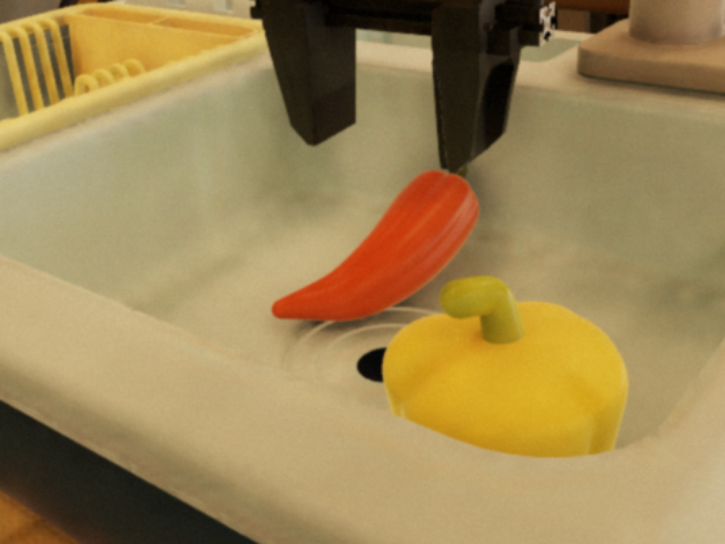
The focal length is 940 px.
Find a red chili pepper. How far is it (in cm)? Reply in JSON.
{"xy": [378, 276], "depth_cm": 28.6}
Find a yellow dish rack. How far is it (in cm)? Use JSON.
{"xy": [144, 46], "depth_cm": 41.1}
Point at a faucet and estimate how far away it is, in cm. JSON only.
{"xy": [724, 60], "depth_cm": 28.9}
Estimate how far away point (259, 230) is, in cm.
35.9
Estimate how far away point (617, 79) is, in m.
0.306
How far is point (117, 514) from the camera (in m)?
0.219
